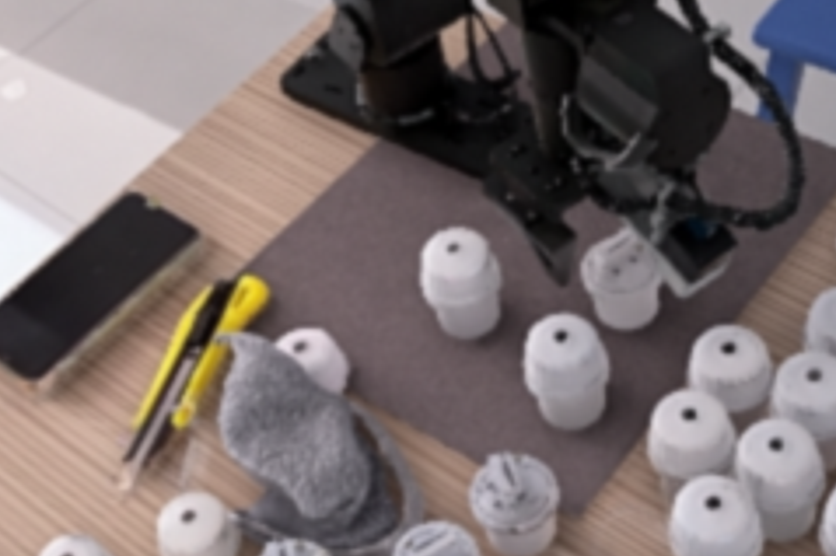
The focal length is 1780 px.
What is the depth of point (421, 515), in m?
1.044
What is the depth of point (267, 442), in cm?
106.2
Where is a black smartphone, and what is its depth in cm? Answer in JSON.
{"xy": [141, 250], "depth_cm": 122.3}
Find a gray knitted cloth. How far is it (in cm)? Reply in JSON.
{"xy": [334, 466], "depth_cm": 103.5}
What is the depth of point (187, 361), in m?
1.146
